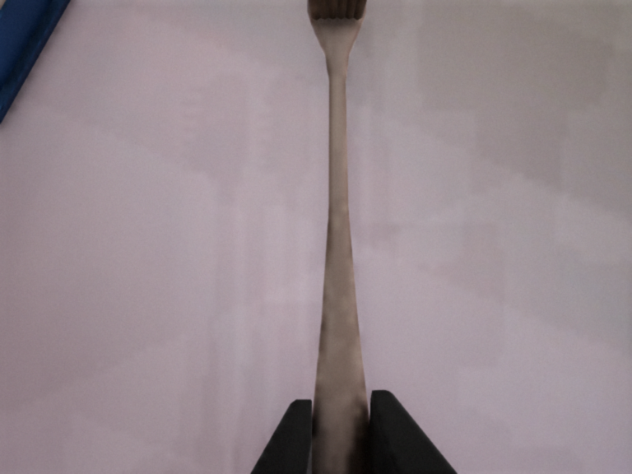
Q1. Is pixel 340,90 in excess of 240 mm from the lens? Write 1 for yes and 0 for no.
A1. 0

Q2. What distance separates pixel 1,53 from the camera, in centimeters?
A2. The depth is 16.7 cm.

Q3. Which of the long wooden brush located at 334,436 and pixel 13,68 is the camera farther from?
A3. The more distant is pixel 13,68.

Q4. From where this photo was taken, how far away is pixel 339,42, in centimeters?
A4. That's 12.9 cm.

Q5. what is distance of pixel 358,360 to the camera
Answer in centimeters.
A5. I'd say 11.5 cm.

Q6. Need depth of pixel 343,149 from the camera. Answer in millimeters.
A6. Its depth is about 124 mm.

